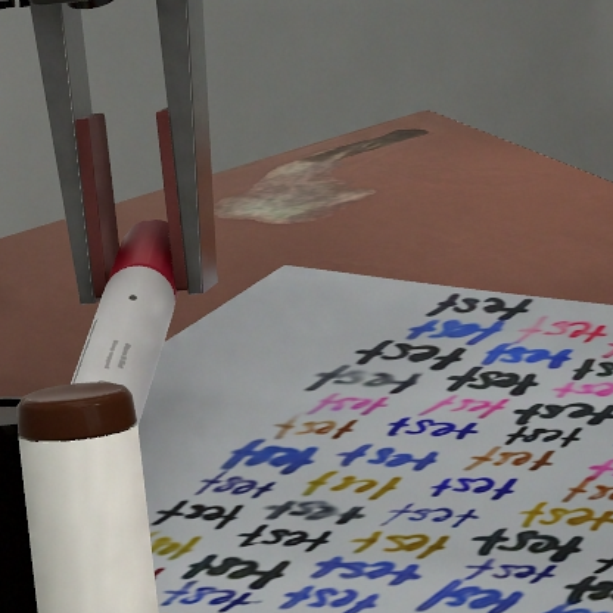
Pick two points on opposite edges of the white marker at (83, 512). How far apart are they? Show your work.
Actual size ~ 1.5 cm
Opposite edges: (28, 519), (147, 506)
Size in pixels = sqrt((147 - 28)**2 + (519 - 506)**2) = 120 px
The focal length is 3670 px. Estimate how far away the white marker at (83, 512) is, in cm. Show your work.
Distance from the camera = focal length * actual size / size in pixels = 3670 * 1.5 / 120 = 45.9 cm
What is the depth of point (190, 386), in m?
0.89
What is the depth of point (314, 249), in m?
0.97
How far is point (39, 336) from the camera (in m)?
0.94
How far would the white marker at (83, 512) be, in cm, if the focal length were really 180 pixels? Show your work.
Distance from the camera = focal length * actual size / size in pixels = 180 * 1.5 / 120 = 2.2 cm
